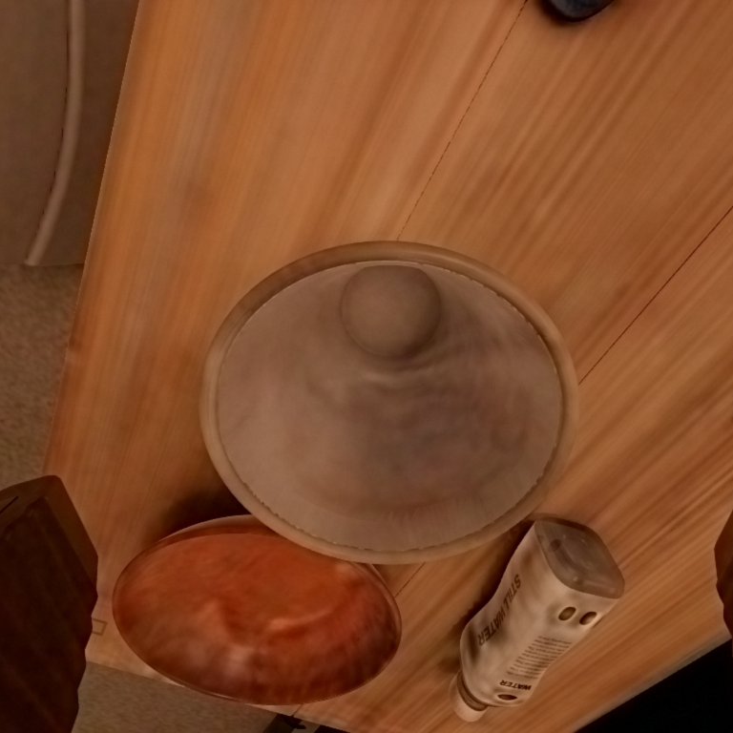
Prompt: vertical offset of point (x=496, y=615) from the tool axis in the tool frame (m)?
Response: Down 0.25 m

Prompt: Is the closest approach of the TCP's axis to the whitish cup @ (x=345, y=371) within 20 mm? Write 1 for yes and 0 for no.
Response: 0

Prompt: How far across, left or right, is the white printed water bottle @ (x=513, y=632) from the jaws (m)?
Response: Right 0.09 m

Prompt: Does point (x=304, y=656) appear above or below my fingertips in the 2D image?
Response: Below

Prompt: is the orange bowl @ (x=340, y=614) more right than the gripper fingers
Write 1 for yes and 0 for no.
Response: 0

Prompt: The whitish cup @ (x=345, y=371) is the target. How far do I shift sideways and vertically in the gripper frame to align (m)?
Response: Left 0.03 m and down 0.02 m

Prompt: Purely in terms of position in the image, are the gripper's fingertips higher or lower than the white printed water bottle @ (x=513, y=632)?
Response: Higher

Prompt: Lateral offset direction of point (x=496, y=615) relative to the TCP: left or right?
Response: Right

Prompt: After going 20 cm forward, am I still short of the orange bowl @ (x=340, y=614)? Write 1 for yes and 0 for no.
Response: 0

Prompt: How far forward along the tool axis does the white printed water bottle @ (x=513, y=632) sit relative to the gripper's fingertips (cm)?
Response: 10 cm

